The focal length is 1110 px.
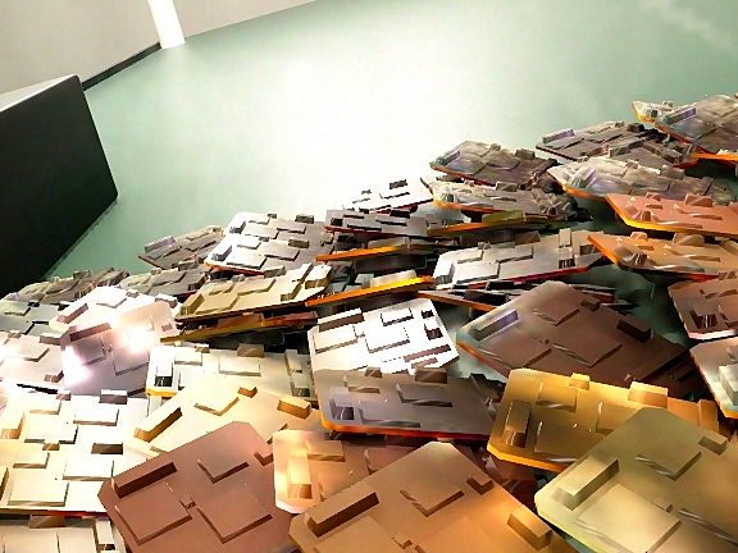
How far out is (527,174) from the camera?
0.478 metres

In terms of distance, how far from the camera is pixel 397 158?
2.117ft

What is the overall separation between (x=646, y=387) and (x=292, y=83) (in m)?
0.966

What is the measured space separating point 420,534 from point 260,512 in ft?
0.153

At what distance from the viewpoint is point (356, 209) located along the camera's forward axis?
1.589 ft

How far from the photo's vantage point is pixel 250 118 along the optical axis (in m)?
0.995

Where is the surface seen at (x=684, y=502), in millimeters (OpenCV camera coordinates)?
(56, 40, 197)

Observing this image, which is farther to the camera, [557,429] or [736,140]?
[736,140]

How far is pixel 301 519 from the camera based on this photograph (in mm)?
213

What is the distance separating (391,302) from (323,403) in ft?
0.300

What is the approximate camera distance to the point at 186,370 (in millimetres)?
324

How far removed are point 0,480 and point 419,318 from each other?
0.129 metres

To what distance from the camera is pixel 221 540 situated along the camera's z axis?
0.236 m

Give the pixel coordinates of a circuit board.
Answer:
(424, 400)

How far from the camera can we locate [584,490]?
0.644 ft

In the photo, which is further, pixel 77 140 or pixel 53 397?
pixel 77 140

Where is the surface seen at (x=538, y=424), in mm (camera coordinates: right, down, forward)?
(35, 31, 231)

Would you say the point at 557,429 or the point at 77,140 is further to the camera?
the point at 77,140
